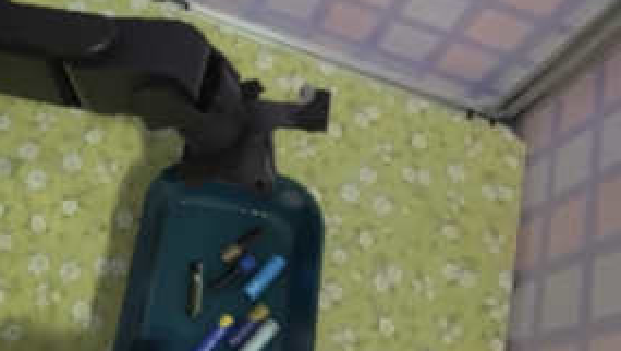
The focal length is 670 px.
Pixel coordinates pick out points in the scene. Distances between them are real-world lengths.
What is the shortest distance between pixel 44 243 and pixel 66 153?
0.336ft

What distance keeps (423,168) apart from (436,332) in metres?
0.185

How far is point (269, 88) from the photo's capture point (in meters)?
0.791

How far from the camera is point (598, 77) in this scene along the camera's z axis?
2.574 ft

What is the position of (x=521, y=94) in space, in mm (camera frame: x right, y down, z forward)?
(245, -98, 879)

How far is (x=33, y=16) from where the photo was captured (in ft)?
1.662

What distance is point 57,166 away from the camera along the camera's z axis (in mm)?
678

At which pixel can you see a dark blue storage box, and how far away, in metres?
(162, 243), 0.639 metres

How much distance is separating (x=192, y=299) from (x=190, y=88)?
215 millimetres

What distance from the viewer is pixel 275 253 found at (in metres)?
0.666

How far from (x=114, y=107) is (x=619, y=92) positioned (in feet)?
1.650

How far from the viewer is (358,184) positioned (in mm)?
778

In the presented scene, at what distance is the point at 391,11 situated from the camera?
82.2 cm

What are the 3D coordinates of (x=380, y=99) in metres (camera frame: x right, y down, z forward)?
(0.077, -0.091, 0.828)

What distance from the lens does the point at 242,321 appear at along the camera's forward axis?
62.0 cm
